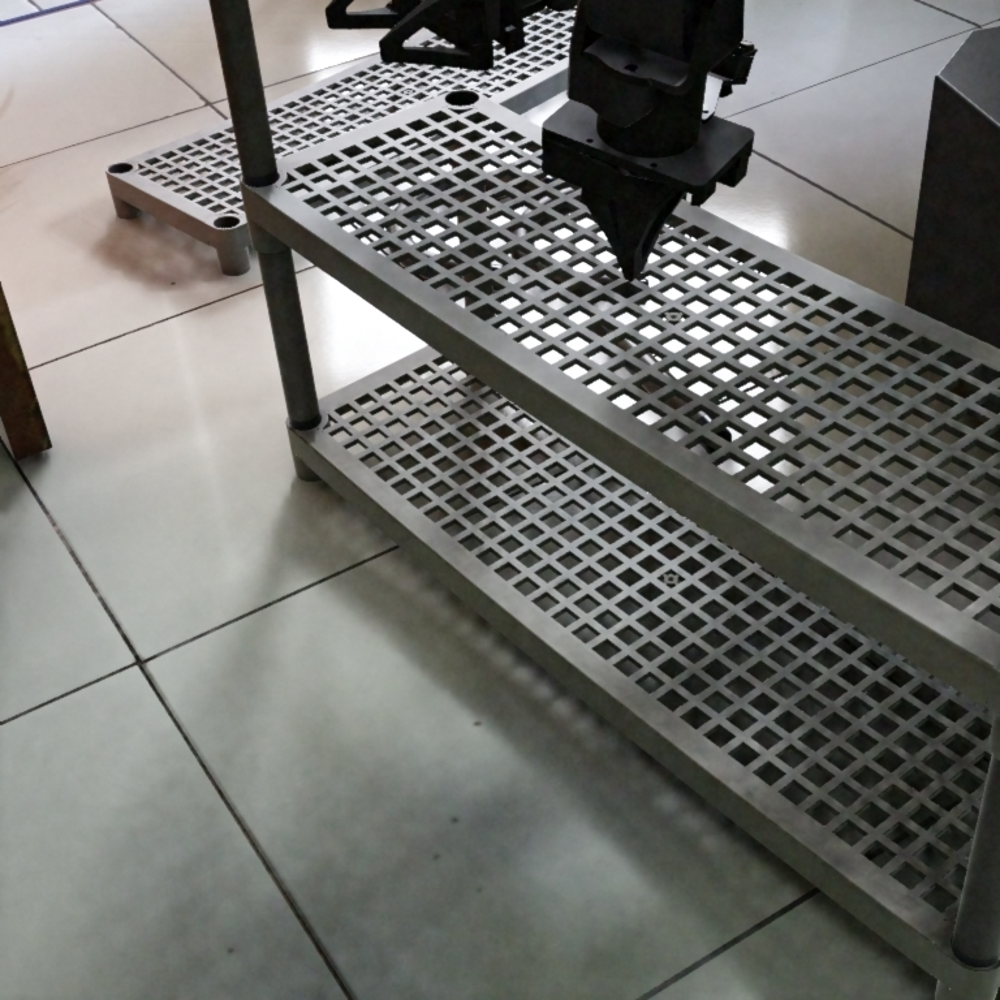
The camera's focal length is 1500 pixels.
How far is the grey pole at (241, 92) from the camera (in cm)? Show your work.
Physical size ≈ 2.4 cm
Endpoints: (226, 95), (263, 88)
Size in pixels = sqrt((263 - 226)^2 + (95 - 88)^2) = 38 px
Distance from the camera = focal length * physical size / size in pixels = 1500 * 2.4 / 38 = 94.7 cm
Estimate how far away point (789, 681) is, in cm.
92.2
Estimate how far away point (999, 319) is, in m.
1.082
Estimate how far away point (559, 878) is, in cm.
87.0
